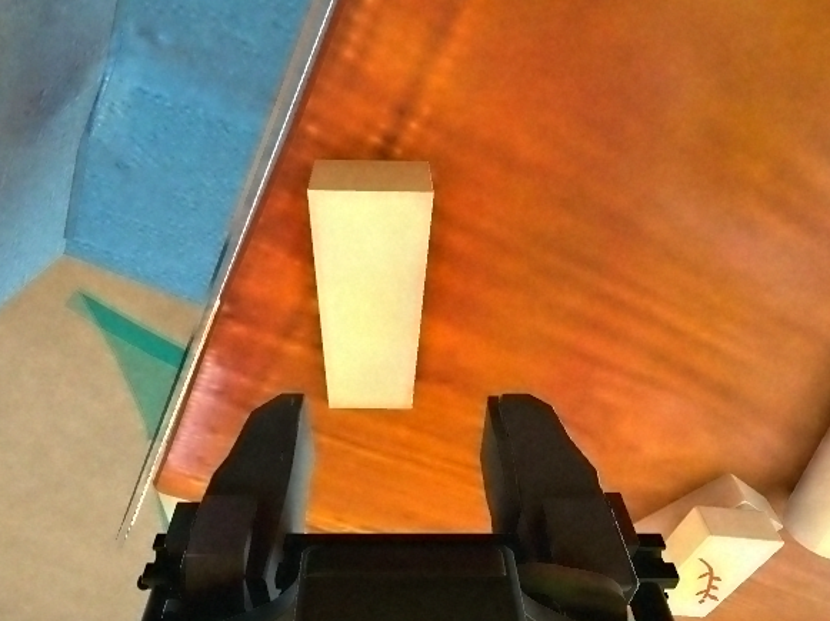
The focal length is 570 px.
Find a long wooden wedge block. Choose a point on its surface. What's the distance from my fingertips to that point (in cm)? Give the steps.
Where the fingertips would meet: pixel (396, 409), depth ≈ 14.4 cm
Long wooden wedge block: pixel (369, 336), depth ≈ 17.3 cm
Forward = object depth - fingertip depth = 17.3 - 14.4 = 2.9 cm
Right of the fingertips ≈ -0.8 cm
Down from the fingertips ≈ -1.9 cm
Distance = √(forward² + right² + down²) = √(2.9² + (-0.8)² + (-1.9)²) = 3.6 cm
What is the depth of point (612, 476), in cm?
23.2
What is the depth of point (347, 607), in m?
0.068
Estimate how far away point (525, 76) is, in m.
0.135
